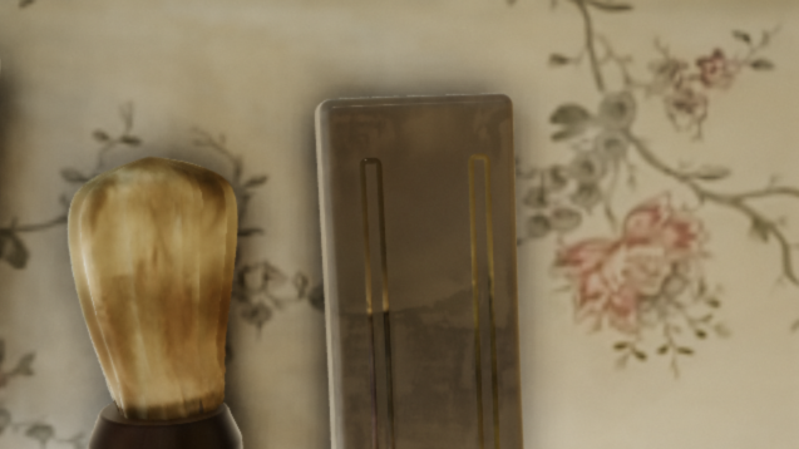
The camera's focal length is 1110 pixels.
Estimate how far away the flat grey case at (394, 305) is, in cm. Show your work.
Actual size ≈ 4.4 cm
Opposite edges: (325, 308), (517, 301)
Apparent size = sqrt((517 - 325)^2 + (308 - 301)^2) = 192 px
Depth = focal length * actual size / apparent size = 1110 * 4.4 / 192 = 25.4 cm
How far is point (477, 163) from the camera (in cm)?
24.9
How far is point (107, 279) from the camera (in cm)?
23.1
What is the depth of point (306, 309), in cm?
26.2
